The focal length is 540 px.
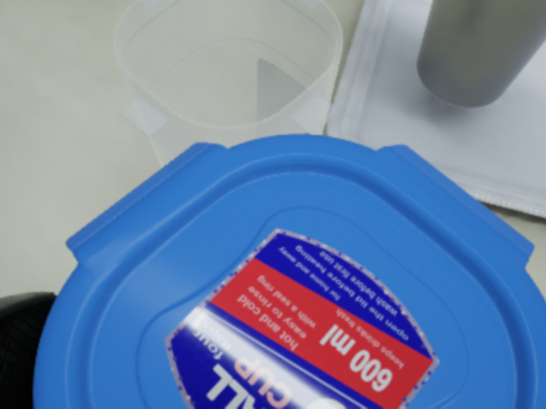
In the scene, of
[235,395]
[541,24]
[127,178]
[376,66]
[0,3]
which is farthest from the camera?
[0,3]

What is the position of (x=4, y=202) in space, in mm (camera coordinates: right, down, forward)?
(-170, -1, 349)

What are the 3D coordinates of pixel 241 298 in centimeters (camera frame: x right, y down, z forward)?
(-0.5, 1.6, 9.3)

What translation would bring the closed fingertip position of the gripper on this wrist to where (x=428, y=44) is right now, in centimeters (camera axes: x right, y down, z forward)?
(9.1, -12.3, 23.0)

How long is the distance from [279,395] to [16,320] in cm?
4.2

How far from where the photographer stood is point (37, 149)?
1.203 feet

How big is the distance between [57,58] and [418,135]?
0.880ft

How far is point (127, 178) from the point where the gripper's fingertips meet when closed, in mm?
280

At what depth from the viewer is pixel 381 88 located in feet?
1.28

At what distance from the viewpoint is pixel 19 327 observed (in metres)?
0.09

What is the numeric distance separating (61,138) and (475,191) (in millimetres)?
277

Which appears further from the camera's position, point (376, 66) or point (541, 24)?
point (376, 66)

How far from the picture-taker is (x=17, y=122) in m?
0.38

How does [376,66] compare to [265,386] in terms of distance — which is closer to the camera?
[265,386]

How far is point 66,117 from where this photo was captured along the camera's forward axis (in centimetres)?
37.9

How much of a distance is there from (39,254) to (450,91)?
0.27m

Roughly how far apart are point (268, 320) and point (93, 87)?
1.122ft

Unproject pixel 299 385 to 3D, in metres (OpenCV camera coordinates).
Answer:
(0.004, 0.029, 0.086)

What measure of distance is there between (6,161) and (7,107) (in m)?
0.04

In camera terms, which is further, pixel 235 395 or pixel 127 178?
pixel 127 178

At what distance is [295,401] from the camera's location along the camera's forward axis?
0.09 m

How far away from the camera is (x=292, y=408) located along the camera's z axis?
0.09 meters

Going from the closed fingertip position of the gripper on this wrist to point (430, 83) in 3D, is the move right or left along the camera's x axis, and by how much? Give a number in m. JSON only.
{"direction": "right", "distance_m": 0.096}

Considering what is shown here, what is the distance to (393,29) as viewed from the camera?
41.7cm

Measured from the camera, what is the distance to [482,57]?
30.2 cm

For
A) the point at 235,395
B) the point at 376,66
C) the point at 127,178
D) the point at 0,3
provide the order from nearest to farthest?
the point at 235,395 → the point at 127,178 → the point at 376,66 → the point at 0,3
